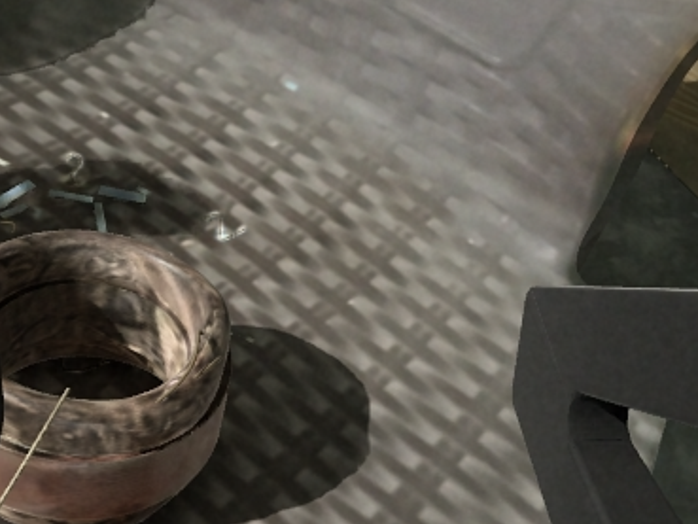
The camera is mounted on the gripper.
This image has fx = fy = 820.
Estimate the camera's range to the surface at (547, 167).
419 mm
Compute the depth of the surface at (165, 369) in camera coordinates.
309 mm
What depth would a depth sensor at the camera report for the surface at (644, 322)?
69 mm
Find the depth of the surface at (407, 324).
381 mm
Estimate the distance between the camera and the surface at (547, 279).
401 mm
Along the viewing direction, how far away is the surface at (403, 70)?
447 mm
